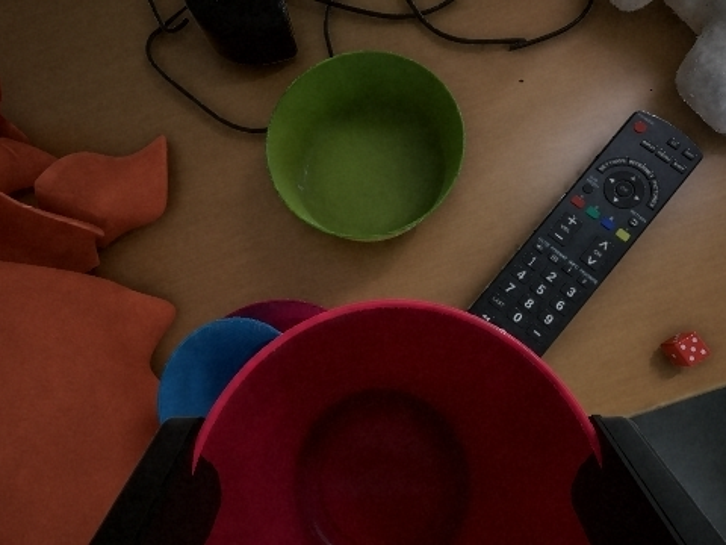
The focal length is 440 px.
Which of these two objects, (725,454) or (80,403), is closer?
(80,403)

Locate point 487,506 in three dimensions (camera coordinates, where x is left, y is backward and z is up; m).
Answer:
(-0.036, -0.124, -0.067)

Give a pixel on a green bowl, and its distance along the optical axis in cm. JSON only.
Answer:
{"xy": [383, 141], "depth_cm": 30.6}

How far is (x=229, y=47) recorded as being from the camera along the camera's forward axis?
307mm

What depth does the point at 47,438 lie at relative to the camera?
212 mm

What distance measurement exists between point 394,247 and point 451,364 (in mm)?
189

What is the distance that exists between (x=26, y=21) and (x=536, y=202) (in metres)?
0.418

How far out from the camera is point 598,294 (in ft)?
0.903

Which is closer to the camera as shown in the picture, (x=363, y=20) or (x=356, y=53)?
(x=356, y=53)

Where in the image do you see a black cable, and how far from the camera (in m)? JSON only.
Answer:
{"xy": [516, 46], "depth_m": 0.305}

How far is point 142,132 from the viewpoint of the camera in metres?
0.326

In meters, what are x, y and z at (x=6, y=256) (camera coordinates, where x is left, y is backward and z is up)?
(0.228, -0.285, 0.010)

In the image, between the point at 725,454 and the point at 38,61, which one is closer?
the point at 38,61

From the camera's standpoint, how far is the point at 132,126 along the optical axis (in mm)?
328

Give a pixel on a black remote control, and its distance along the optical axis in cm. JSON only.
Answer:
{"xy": [605, 220], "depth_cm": 25.7}

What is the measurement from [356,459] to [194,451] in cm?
8.4

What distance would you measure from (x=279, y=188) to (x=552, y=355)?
0.198 metres

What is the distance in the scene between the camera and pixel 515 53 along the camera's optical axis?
30.8cm

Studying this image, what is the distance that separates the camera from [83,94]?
33.7 cm

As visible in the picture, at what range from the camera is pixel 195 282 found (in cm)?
30.3
